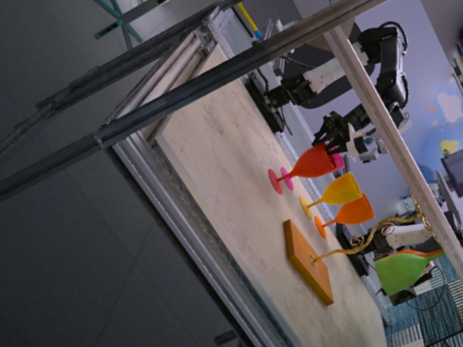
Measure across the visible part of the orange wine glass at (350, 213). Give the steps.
Physical size ≈ 17.9 cm
Endpoints: (318, 229), (370, 204)
Size in the image = √((370 - 318)² + (229 - 204)²) = 58 px
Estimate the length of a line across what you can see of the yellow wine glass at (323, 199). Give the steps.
Physical size ≈ 18.1 cm
Endpoints: (303, 210), (356, 183)
Size in the image = √((356 - 303)² + (210 - 183)²) = 59 px
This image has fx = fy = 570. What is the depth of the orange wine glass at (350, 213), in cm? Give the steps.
Depth = focal length × physical size / size in the image = 570 × 17.9 / 58 = 175.9 cm
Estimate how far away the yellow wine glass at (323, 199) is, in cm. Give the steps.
Depth = focal length × physical size / size in the image = 570 × 18.1 / 59 = 174.9 cm
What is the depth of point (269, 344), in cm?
109.3
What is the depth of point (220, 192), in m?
1.12
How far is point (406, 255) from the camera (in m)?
1.29
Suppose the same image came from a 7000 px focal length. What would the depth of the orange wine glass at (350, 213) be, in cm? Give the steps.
Depth = focal length × physical size / size in the image = 7000 × 17.9 / 58 = 2160.3 cm
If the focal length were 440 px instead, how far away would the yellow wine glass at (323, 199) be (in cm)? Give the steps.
Depth = focal length × physical size / size in the image = 440 × 18.1 / 59 = 135.0 cm
